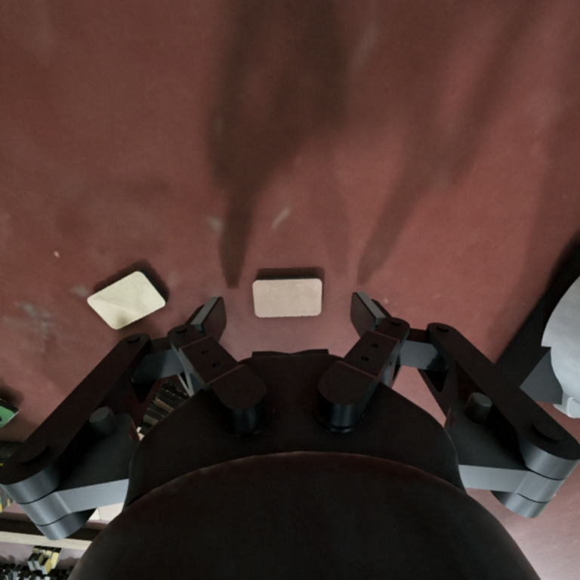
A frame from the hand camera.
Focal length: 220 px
Operator: What's the remaining forward stroke to pixel (67, 338)?
Robot: 0.3 inches
Operator: How far laterally do the gripper fingers have to travel to be aligned with pixel (67, 338)?
A) right 6.7 inches B) left 6.7 inches
Robot: B
Operator: From where the fingers are now, what move reaches pixel (453, 144)? Give all three directions.
A) right 3.7 inches, down 3.8 inches, forward 0.3 inches B) left 3.7 inches, up 3.8 inches, forward 0.3 inches C) right 3.7 inches, up 3.8 inches, forward 0.3 inches D) left 3.7 inches, down 3.8 inches, forward 0.3 inches
Robot: C
Operator: Tell me the horizontal and vertical moves to align the end effector with pixel (236, 10).
A) right 0.9 inches, up 5.9 inches B) left 0.9 inches, down 5.9 inches C) left 0.9 inches, up 5.9 inches D) right 0.9 inches, down 5.9 inches
Robot: C
